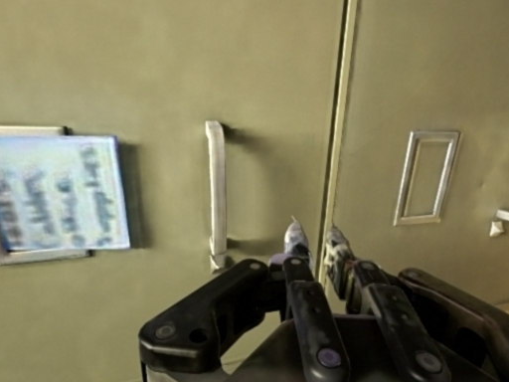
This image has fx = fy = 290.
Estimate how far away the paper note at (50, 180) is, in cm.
19.2
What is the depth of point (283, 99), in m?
0.207
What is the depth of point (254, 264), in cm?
12.2
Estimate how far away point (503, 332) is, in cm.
9.1
